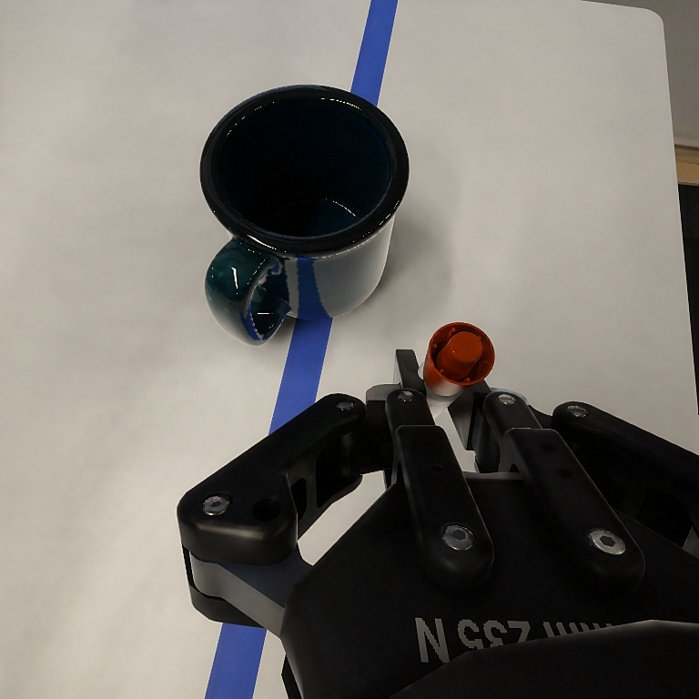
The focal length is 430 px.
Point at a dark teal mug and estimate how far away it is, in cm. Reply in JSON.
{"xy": [322, 255], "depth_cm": 19.8}
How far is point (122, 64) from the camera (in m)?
0.356
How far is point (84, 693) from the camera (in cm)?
21.6
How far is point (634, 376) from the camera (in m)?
0.276
